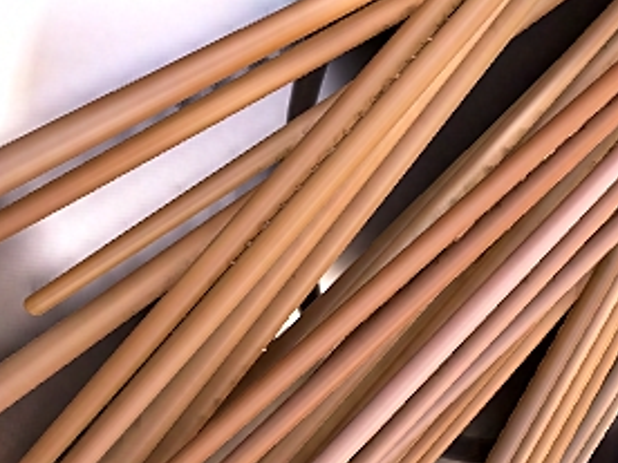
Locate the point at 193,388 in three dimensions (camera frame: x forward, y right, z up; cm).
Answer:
(11.4, -1.7, -2.6)

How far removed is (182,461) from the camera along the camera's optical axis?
112 mm

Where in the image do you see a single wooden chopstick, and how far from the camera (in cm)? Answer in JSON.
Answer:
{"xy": [495, 224], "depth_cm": 11.0}

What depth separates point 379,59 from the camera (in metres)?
0.10

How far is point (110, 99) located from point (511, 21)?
78 mm

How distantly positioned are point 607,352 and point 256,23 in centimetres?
13.5

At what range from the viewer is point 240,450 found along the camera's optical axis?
0.379 ft

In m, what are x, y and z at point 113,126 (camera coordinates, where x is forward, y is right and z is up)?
(0.100, -0.030, 0.020)

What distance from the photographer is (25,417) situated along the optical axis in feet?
0.40

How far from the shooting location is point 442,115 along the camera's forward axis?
105 millimetres

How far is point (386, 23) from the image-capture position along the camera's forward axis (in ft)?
0.33

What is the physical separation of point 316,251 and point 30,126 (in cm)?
5.2

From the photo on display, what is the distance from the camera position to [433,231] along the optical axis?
109mm

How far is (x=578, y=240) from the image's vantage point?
118 mm
